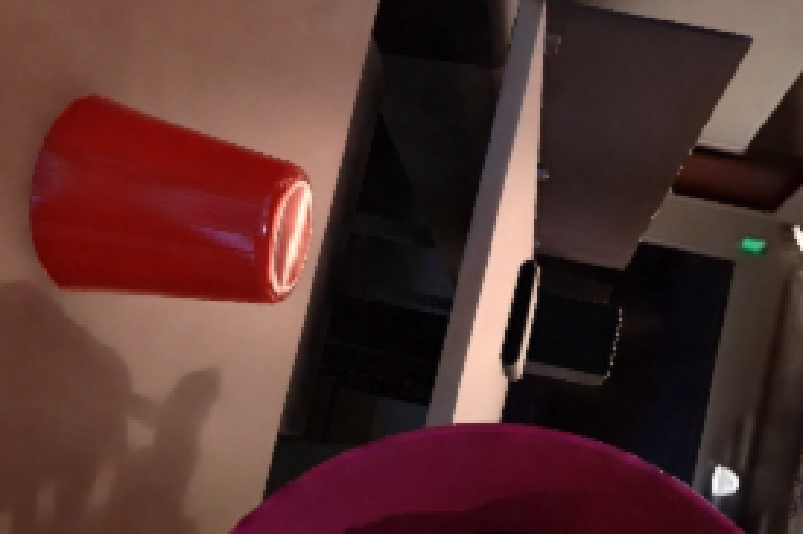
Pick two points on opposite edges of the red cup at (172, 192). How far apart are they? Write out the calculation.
Physical span: about 6.5 cm
Endpoints: (165, 297), (177, 122)
Span in pixels = sqrt((177 - 165)^2 + (297 - 122)^2) = 175 px
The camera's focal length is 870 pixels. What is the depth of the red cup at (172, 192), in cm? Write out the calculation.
Depth = focal length * physical span / span in pixels = 870 * 6.5 / 175 = 32.3 cm
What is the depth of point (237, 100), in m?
0.464
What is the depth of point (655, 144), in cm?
159.6
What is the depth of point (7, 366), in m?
0.311
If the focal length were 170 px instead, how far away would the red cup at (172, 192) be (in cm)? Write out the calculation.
Depth = focal length * physical span / span in pixels = 170 * 6.5 / 175 = 6.3 cm
